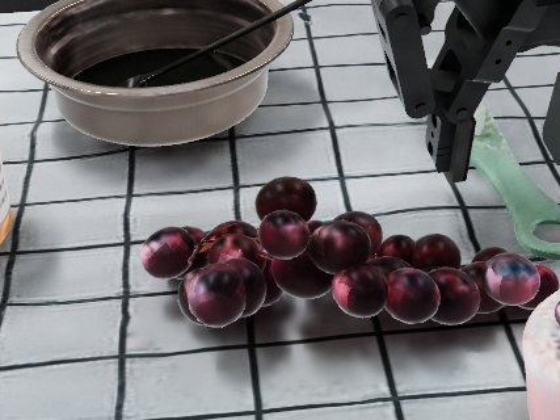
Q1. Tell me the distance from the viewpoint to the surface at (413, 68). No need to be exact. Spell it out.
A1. forty-six centimetres

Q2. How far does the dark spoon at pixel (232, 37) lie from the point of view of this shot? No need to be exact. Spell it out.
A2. fifty-nine centimetres

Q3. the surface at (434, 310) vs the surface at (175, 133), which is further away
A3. the surface at (175, 133)

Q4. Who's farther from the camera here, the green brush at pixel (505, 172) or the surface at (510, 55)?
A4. the green brush at pixel (505, 172)

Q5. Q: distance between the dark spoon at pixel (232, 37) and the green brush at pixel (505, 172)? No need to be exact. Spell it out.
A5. fifteen centimetres

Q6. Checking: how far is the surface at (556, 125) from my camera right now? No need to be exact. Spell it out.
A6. fifty-two centimetres

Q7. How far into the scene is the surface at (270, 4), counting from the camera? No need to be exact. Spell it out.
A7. sixty-one centimetres

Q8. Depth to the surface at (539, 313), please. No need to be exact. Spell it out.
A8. forty centimetres

